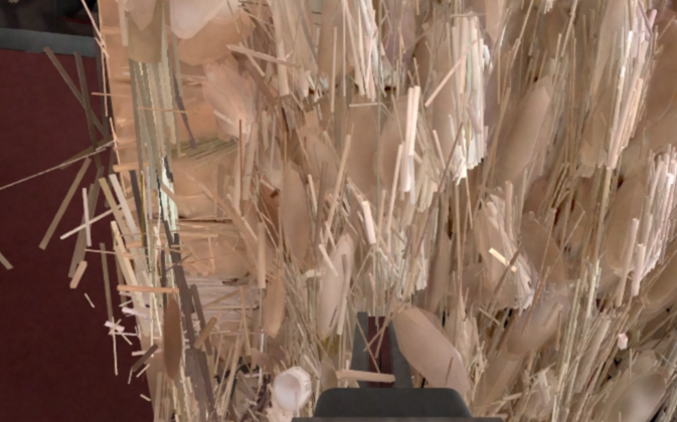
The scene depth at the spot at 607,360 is 213 mm.
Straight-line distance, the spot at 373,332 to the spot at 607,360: 137 mm.
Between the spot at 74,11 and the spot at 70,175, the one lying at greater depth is the spot at 74,11.
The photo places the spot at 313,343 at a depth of 206 mm.
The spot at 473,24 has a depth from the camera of 145 mm.
